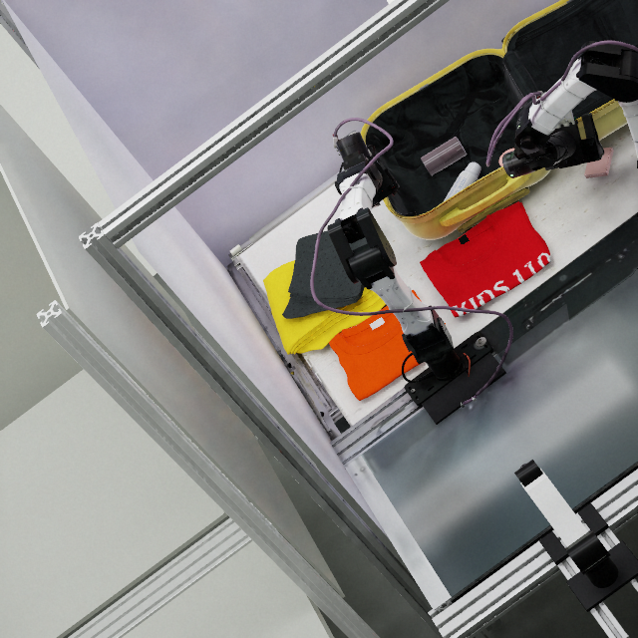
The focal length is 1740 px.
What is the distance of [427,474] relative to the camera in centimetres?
352.7

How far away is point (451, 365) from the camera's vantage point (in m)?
3.62

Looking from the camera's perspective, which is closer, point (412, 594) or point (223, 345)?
point (223, 345)

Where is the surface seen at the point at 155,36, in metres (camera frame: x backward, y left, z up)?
(-3.857, 0.363, 0.626)

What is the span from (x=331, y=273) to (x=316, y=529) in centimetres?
93.2

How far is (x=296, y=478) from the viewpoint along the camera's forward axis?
330.0 cm

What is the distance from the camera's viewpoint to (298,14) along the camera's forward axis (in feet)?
13.03

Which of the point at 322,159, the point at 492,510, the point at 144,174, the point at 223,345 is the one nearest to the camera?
the point at 223,345

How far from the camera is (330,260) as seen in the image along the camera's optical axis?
4.01 metres

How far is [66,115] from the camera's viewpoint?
326.7 cm

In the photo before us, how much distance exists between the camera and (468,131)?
160.61 inches

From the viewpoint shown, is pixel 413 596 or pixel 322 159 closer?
pixel 413 596

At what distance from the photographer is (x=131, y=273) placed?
2.90 metres

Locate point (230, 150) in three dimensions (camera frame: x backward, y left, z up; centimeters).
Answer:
(-284.6, 14.4, 27.6)

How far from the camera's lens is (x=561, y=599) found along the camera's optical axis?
4123 mm

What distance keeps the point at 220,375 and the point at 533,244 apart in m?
0.96

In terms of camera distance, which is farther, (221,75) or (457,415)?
(221,75)

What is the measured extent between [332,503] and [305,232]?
38.33 inches

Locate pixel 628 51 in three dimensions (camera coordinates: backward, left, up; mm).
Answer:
(-3387, -602, 520)

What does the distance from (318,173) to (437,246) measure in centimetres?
46.4

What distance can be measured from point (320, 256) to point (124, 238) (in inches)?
48.31

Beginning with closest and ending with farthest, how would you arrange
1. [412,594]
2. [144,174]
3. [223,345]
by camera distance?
[223,345]
[412,594]
[144,174]

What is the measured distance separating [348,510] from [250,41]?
1.17 metres
